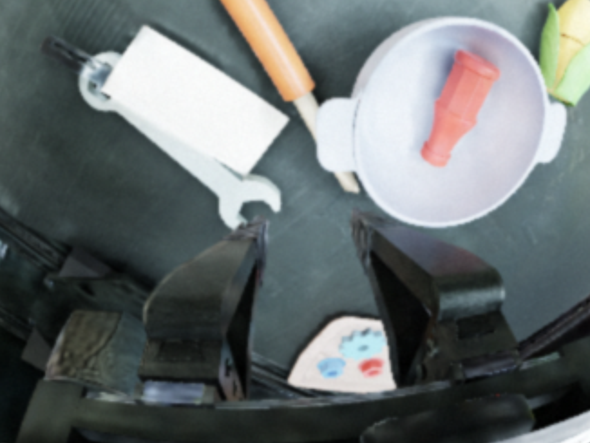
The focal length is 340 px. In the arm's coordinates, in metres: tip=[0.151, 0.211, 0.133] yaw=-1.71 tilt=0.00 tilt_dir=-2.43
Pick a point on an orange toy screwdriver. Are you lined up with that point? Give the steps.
Orange toy screwdriver: pixel (237, 0)
Where the gripper would land: (297, 142)
Offset right in the picture ≈ -0.027 m
Offset up in the picture ≈ 0.092 m
Picture right, in the arm's axes = (cos(yaw), sin(yaw)) = (cos(-1.71), sin(-1.71)) = (-0.139, -0.990)
Picture up, in the arm's axes = (-sin(yaw), cos(yaw)) = (0.990, -0.139)
Move = offset right × picture right + offset up × picture up = -0.027 × (-0.139, -0.990) + 0.092 × (0.990, -0.139) = (0.095, 0.014) m
Target = tip + move = (0.151, 0.211) + (0.095, 0.014) = (0.246, 0.225) m
Length of the move = √(0.095² + 0.014²) = 0.096 m
Lined up (within 0.02 m)? 0.096 ≥ 0.02, so no
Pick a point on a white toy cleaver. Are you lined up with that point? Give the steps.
White toy cleaver: pixel (230, 118)
Where the gripper would land: (297, 142)
Offset right in the picture ≈ -0.040 m
Offset up in the picture ≈ 0.023 m
Picture right, in the arm's axes = (cos(yaw), sin(yaw)) = (cos(-1.71), sin(-1.71)) = (-0.139, -0.990)
Picture up, in the arm's axes = (-sin(yaw), cos(yaw)) = (0.990, -0.139)
Move = offset right × picture right + offset up × picture up = -0.040 × (-0.139, -0.990) + 0.023 × (0.990, -0.139) = (0.028, 0.036) m
Target = tip + move = (0.151, 0.211) + (0.028, 0.036) = (0.179, 0.247) m
Length of the move = √(0.028² + 0.036²) = 0.046 m
Lined up (within 0.02 m)? 0.046 ≥ 0.02, so no
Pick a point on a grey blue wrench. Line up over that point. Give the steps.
Grey blue wrench: pixel (228, 196)
Where the gripper would land: (297, 142)
Offset right in the picture ≈ -0.048 m
Offset up in the picture ≈ -0.032 m
Picture right, in the arm's axes = (cos(yaw), sin(yaw)) = (cos(-1.71), sin(-1.71)) = (-0.139, -0.990)
Picture up, in the arm's axes = (-sin(yaw), cos(yaw)) = (0.990, -0.139)
Move = offset right × picture right + offset up × picture up = -0.048 × (-0.139, -0.990) + (-0.032) × (0.990, -0.139) = (-0.025, 0.052) m
Target = tip + move = (0.151, 0.211) + (-0.025, 0.052) = (0.126, 0.263) m
Length of the move = √((-0.025)² + 0.052²) = 0.058 m
Lined up before moving (within 0.02 m)? 0.058 ≥ 0.02, so no
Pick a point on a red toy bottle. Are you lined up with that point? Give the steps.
Red toy bottle: pixel (449, 118)
Where the gripper would land: (297, 142)
Offset right in the picture ≈ 0.088 m
Offset up in the picture ≈ 0.026 m
Picture right, in the arm's axes = (cos(yaw), sin(yaw)) = (cos(-1.71), sin(-1.71)) = (-0.139, -0.990)
Picture up, in the arm's axes = (-sin(yaw), cos(yaw)) = (0.990, -0.139)
Move = offset right × picture right + offset up × picture up = 0.088 × (-0.139, -0.990) + 0.026 × (0.990, -0.139) = (0.014, -0.091) m
Target = tip + move = (0.151, 0.211) + (0.014, -0.091) = (0.165, 0.120) m
Length of the move = √(0.014² + (-0.091)²) = 0.092 m
Lined up (within 0.02 m)? 0.092 ≥ 0.02, so no
